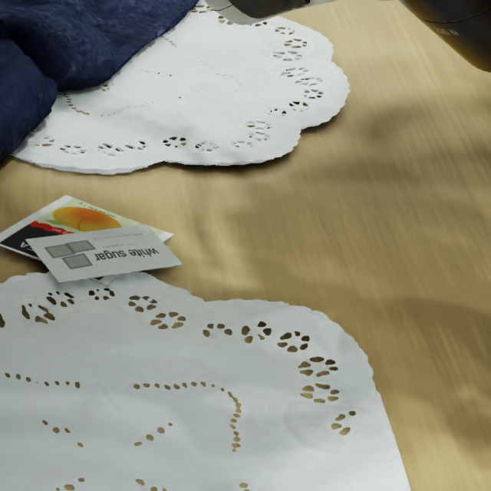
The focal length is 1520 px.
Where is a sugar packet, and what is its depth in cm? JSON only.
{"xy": [133, 246], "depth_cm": 65.0}
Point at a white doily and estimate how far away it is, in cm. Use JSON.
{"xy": [285, 425], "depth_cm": 56.8}
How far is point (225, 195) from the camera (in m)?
0.72
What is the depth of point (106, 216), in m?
0.68
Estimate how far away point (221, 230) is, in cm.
68.8
